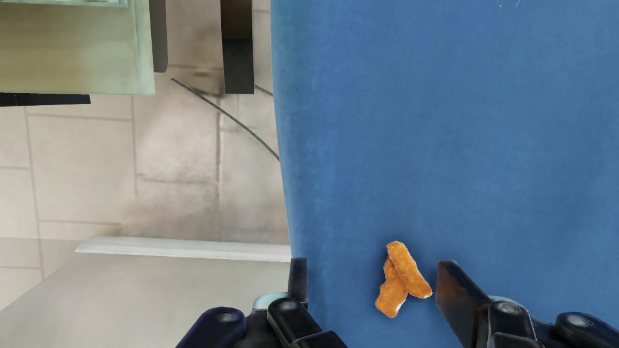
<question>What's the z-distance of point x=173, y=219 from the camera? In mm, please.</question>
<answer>1108 mm</answer>
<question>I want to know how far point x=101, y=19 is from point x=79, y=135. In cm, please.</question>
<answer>95.9 cm</answer>
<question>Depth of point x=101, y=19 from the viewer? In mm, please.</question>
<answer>240 mm</answer>
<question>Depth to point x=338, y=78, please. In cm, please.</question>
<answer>16.3 cm</answer>
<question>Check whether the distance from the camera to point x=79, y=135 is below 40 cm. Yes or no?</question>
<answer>no</answer>
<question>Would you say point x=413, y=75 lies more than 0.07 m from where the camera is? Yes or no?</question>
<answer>yes</answer>
